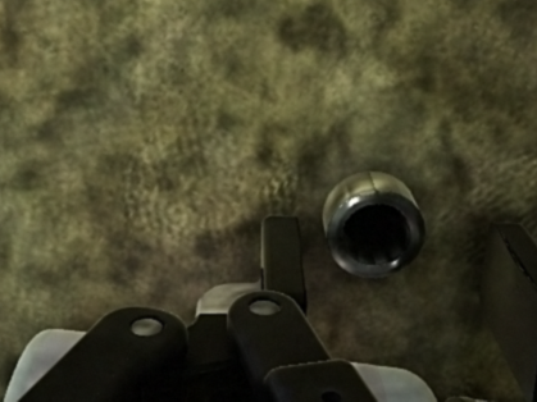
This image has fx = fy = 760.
object width the small hollow cylinder - 0.02 metres
